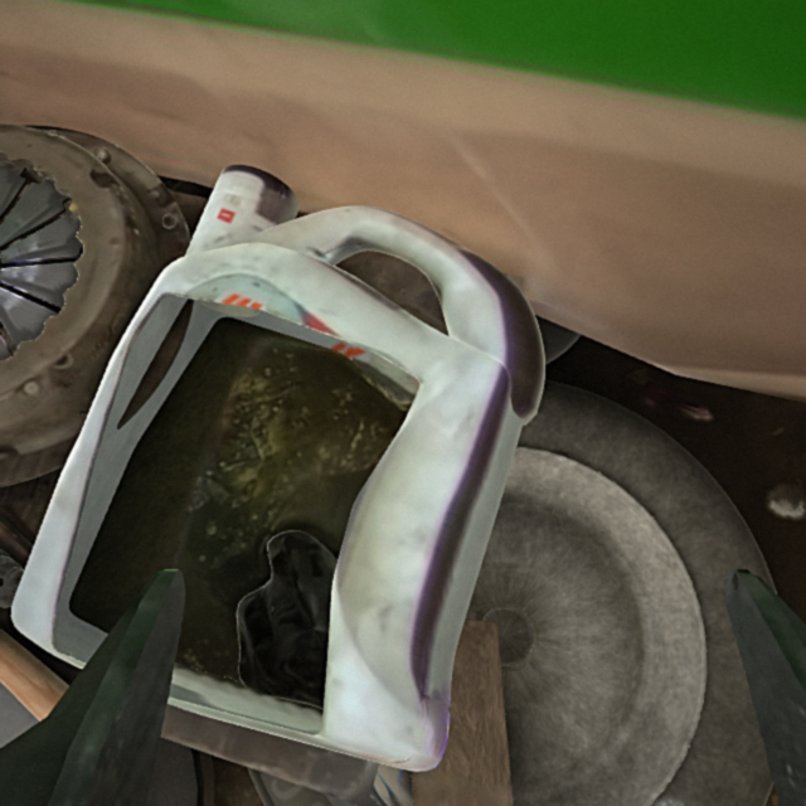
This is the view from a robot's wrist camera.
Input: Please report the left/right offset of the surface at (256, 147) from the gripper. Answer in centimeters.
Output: Left by 10 cm.
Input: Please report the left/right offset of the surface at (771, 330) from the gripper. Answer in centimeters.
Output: Right by 24 cm.
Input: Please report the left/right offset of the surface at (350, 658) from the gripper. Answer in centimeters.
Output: Left by 3 cm.
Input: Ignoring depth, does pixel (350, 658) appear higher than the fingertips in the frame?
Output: No.
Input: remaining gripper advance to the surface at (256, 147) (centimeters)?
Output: 37 cm.
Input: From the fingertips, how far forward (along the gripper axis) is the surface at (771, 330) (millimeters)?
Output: 333 mm.
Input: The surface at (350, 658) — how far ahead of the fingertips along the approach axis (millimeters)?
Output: 98 mm.
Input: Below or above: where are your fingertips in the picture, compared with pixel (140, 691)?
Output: Above.
